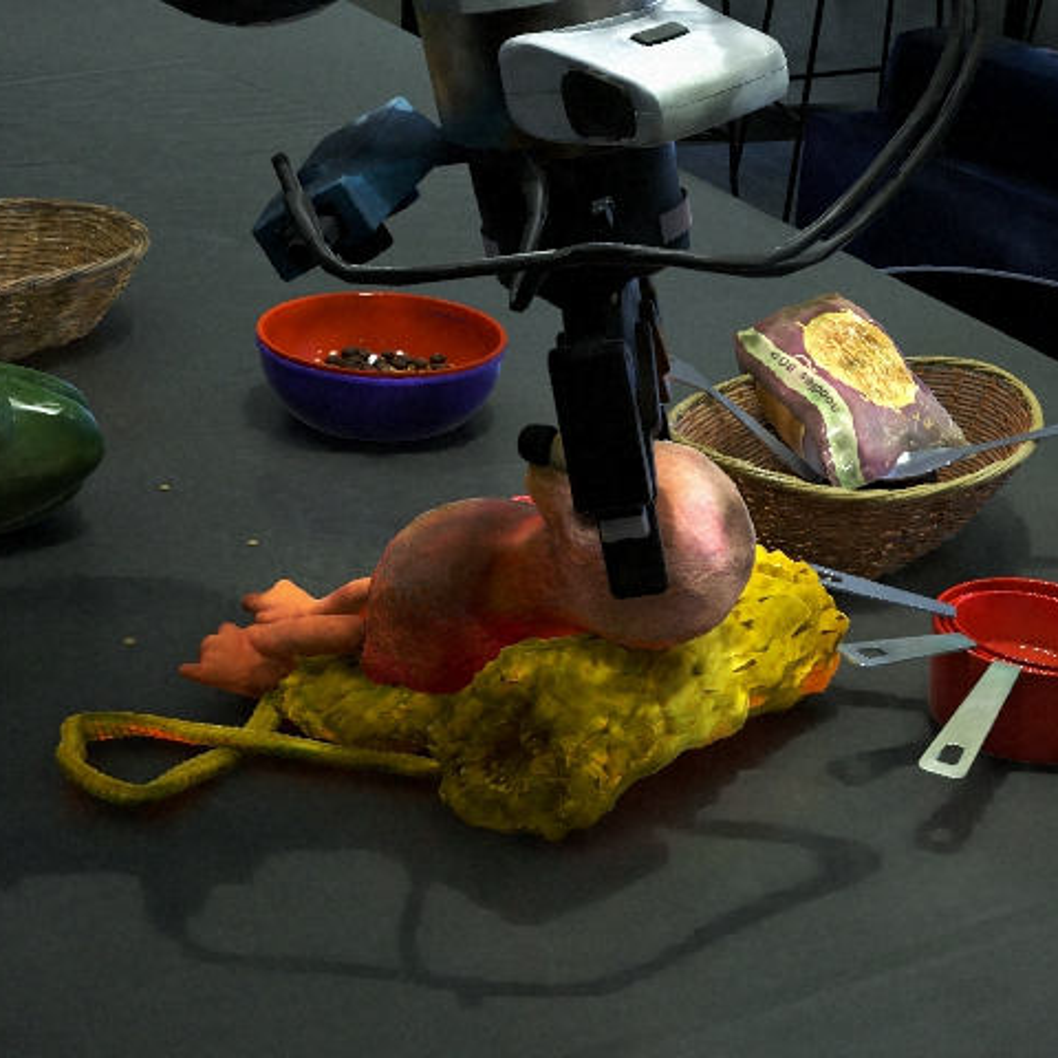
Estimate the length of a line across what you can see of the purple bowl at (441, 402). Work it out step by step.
Actual size ≈ 11.8 cm
Edge pixels: (268, 384), (489, 396)
Size in pixels = √((489 - 268)² + (396 - 384)²) = 221 px
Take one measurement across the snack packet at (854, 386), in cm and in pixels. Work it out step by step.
Actual size ≈ 8.1 cm
Edge pixels: (785, 440), (901, 351)
Size in pixels = √((901 - 785)² + (440 - 351)²) = 146 px
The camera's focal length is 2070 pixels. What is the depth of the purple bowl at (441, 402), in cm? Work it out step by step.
Distance from the camera = focal length × actual size / size in pixels = 2070 × 11.8 / 221 = 110.5 cm
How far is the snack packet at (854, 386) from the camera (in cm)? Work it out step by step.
Distance from the camera = focal length × actual size / size in pixels = 2070 × 8.1 / 146 = 114.8 cm
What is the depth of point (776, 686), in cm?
85.1
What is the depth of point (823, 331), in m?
1.111
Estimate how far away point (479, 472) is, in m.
1.108
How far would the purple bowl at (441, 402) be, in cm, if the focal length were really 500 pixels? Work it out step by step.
Distance from the camera = focal length × actual size / size in pixels = 500 × 11.8 / 221 = 26.7 cm
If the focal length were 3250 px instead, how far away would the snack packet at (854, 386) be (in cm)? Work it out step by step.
Distance from the camera = focal length × actual size / size in pixels = 3250 × 8.1 / 146 = 180.3 cm
